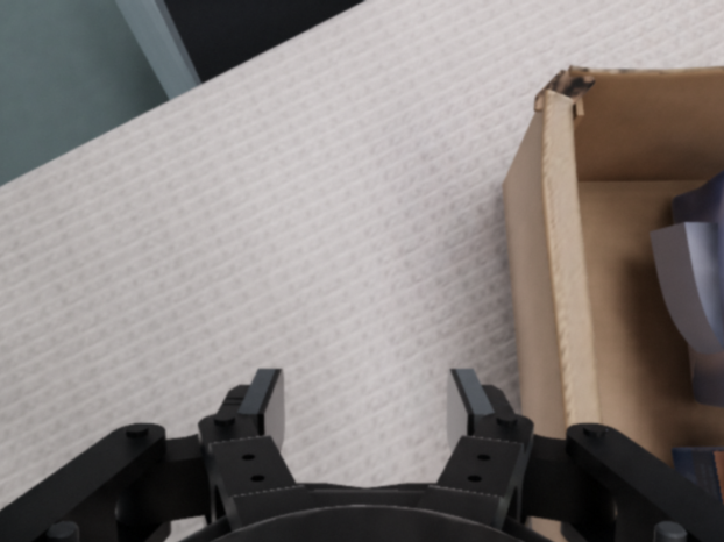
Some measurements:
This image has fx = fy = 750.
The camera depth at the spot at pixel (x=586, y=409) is 24.1 centimeters.
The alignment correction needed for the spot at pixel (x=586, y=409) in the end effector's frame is 7.1 centimeters right and 1.3 centimeters down.
